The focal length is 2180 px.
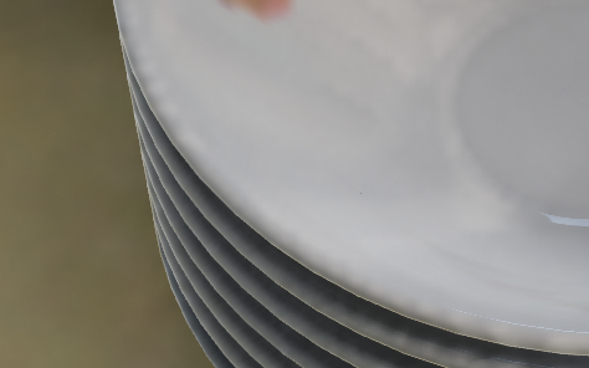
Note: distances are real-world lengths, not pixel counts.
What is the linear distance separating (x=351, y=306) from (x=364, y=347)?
0.010 m

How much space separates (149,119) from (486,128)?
6.7 centimetres

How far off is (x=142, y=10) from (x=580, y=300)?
0.076 m

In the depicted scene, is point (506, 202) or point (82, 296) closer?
point (506, 202)

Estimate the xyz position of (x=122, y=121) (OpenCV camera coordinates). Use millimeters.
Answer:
(-35, -13, 448)

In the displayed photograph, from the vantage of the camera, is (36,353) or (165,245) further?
(36,353)

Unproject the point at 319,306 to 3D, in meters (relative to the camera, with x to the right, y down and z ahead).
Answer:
(0.003, 0.017, 0.299)

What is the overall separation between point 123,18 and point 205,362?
11.6 cm

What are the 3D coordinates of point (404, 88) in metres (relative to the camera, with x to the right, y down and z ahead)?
(0.018, -0.016, 0.359)

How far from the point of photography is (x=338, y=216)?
12.15 inches

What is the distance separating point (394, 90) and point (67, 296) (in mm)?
98

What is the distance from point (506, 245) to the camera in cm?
33.5

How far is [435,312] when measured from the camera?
285 millimetres

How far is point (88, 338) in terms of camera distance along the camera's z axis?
41.9 cm

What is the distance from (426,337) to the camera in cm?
29.5

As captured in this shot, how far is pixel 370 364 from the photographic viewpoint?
304mm

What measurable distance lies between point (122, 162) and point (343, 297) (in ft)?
0.493

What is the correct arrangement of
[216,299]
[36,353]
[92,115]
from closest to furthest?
[216,299] < [36,353] < [92,115]

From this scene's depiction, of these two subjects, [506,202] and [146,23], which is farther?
[506,202]

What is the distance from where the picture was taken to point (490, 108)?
361 millimetres

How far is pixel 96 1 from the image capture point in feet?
1.528

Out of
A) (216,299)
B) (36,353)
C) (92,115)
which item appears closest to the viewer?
(216,299)

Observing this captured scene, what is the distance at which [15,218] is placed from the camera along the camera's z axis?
43.6cm
